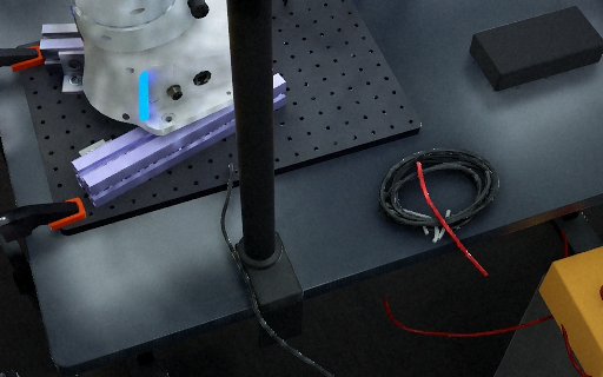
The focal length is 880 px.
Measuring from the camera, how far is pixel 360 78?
114.1 cm

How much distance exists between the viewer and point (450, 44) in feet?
3.926

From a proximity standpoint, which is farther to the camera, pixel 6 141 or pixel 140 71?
pixel 6 141

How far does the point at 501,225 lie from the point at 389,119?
0.193 meters

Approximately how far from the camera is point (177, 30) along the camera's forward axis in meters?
0.950

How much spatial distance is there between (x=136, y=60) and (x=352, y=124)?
29.0 centimetres

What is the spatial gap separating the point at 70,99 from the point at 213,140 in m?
0.199

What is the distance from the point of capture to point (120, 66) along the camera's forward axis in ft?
3.146

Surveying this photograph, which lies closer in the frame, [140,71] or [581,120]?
[140,71]

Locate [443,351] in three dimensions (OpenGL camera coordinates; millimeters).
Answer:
(279, -321, -1728)

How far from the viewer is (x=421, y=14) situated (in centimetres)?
122.8

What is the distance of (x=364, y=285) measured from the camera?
5.932 ft

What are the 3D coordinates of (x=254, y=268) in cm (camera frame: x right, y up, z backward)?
(-5.1, -8.7, -96.5)

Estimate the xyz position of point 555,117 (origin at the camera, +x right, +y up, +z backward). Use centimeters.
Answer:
(32.6, 9.1, -112.7)

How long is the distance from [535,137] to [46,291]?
62.0 cm

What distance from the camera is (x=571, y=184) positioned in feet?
3.504

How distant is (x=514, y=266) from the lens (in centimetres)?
183.9

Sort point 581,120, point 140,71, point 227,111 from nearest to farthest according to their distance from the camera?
point 140,71 < point 227,111 < point 581,120

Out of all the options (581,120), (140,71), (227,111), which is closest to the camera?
(140,71)

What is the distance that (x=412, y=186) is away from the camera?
106.2cm

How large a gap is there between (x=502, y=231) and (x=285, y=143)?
282 millimetres

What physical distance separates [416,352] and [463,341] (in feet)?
0.325

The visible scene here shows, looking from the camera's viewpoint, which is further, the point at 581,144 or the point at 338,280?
the point at 581,144
